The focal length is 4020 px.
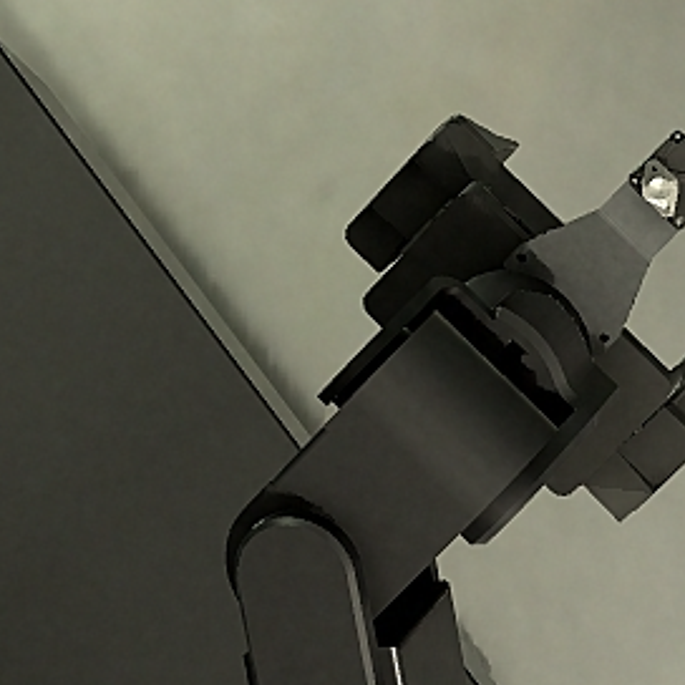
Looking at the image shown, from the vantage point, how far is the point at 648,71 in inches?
99.54

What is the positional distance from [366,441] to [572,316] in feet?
0.363

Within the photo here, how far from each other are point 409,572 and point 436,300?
3.74 inches

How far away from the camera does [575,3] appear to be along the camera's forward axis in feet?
8.324

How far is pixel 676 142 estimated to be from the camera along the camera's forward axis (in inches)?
53.50

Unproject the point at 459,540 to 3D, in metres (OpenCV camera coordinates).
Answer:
(0.073, 0.124, 2.511)

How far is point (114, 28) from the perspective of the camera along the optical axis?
256.4cm

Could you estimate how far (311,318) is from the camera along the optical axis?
8.313 ft

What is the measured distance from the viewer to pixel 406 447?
4.326 ft

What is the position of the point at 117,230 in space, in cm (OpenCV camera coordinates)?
(-12.8, -6.4, 230.1)

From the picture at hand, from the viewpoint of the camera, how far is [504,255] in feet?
4.604

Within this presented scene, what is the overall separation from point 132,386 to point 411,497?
97.9cm

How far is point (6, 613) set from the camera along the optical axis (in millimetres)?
2286

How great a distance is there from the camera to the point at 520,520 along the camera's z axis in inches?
98.75

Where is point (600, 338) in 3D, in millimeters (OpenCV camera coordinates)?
(90, -1, 1398)
